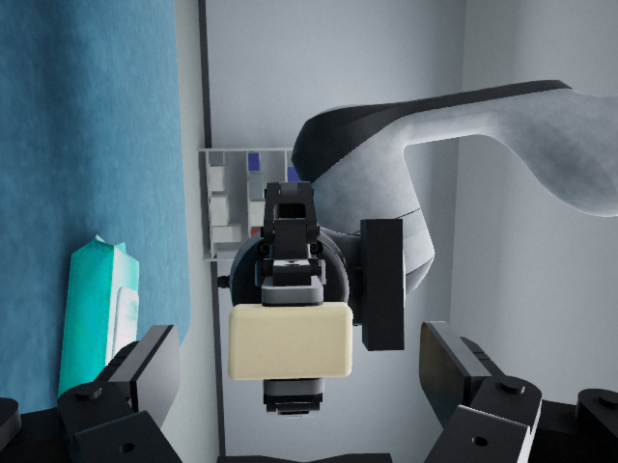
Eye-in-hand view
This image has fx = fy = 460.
<question>how far is it pixel (43, 284) to pixel (173, 146)
Give it in m. Digits only.</question>
<answer>0.496</answer>
<question>Work out how far the yellow block at (257, 331) is from the camera's viewpoint. Give it in m. Digits only.</question>
<answer>0.155</answer>
<question>Work out which of pixel (173, 11) and pixel (111, 384) is closer to the camera.</question>
<answer>pixel (111, 384)</answer>
<question>what's the real distance the yellow block at (257, 331) to pixel (111, 384)
Give it in m. Digits only.</question>
<answer>0.059</answer>
<question>How far are pixel (495, 432) and pixel (173, 11) from each other? Give it in m. Digits only.</question>
<answer>0.937</answer>
